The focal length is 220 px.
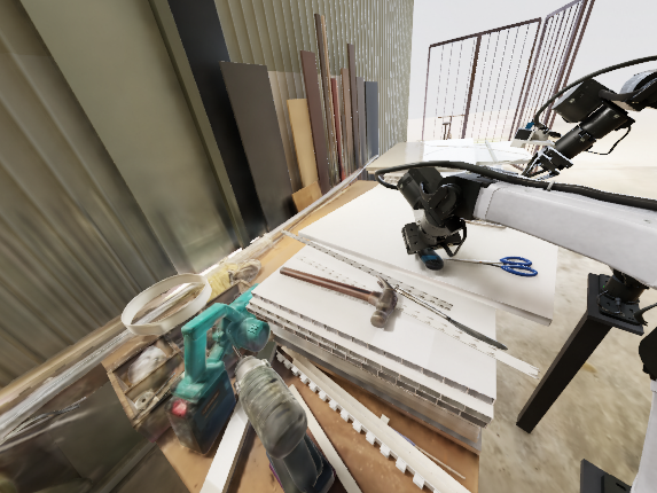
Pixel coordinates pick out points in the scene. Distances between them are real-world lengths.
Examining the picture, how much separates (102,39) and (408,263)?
152.3 cm

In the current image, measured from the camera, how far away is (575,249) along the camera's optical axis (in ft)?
0.779

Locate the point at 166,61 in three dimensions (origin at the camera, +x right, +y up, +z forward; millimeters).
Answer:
(-835, 955, 1106)

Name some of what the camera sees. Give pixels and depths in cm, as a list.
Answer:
- white strip (236, 436): 47.0 cm
- hammer (383, 308): 43.4 cm
- teal cordless blower (206, 382): 47.5 cm
- hollow shelf board (460, 370): 34.8 cm
- cordless drill (290, 425): 28.3 cm

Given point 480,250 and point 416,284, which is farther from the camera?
point 480,250

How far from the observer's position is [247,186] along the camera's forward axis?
1.641 metres

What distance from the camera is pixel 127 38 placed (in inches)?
38.24

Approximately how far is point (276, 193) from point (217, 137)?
568 mm

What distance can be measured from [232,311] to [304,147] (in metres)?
1.752

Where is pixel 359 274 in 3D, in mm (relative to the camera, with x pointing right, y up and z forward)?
(75, -68, 566)

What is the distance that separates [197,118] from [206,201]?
1.559ft

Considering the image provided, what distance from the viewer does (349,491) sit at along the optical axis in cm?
40.7

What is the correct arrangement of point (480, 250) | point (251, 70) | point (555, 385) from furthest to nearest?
point (251, 70) → point (555, 385) → point (480, 250)

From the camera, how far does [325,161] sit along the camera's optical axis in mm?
2223

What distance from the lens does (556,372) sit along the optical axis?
2.795 feet

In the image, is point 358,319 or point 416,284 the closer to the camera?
point 358,319

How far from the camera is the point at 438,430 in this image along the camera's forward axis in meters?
0.460

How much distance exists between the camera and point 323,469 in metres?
0.397
